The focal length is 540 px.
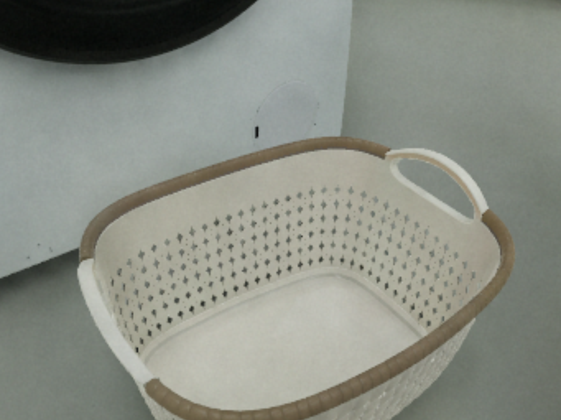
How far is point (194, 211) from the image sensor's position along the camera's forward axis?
0.450 metres

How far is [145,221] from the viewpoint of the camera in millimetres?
420

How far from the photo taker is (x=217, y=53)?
53.3cm

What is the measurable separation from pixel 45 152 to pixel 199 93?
17.4cm

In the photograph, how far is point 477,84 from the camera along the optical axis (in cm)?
101.1

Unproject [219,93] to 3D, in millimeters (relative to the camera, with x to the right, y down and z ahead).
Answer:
(-65, -125, 562)

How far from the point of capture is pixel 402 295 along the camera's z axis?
51.3 cm

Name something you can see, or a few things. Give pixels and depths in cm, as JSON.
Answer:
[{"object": "white laundry basket", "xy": [338, 345], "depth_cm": 48.0}]

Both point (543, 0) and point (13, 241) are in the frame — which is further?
point (543, 0)

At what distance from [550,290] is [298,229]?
29.7 centimetres

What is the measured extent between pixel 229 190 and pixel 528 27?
1.310m

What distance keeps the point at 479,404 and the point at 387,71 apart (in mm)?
758

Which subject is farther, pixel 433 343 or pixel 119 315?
pixel 119 315

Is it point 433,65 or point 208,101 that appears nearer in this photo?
point 208,101

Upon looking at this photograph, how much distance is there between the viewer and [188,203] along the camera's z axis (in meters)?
0.442

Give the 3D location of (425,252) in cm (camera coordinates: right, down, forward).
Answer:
(13.2, 4.0, 47.6)

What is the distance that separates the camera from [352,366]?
461mm

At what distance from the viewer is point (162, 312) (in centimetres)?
47.2
